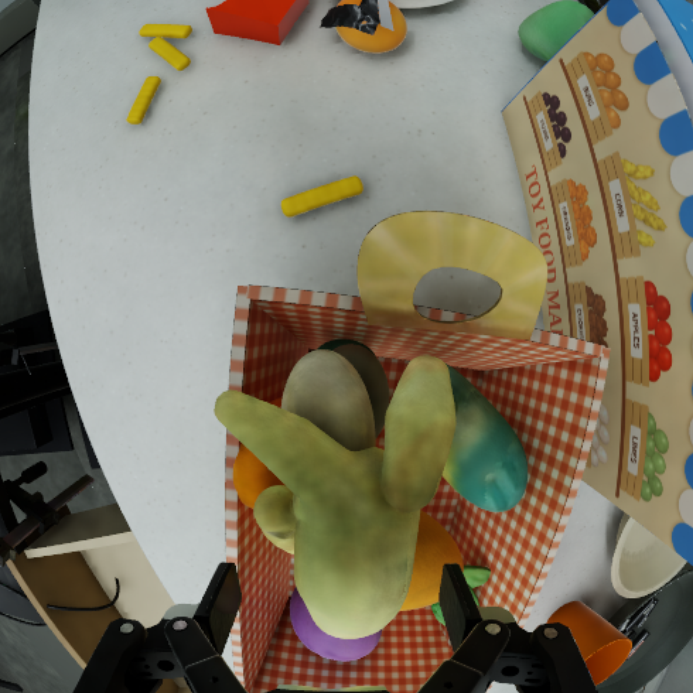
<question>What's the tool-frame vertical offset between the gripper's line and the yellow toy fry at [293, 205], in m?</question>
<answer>0.182 metres up in the wrist view.</answer>
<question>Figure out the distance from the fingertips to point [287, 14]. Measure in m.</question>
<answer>It measures 0.362 metres.</answer>
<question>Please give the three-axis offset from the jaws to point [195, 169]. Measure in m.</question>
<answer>Travel 0.106 metres to the left, 0.221 metres up and 0.109 metres forward.</answer>
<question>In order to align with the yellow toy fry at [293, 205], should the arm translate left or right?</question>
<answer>From what I can see, left.</answer>
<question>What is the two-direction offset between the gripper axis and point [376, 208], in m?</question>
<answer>Move the gripper 0.022 metres to the right and 0.183 metres up.</answer>
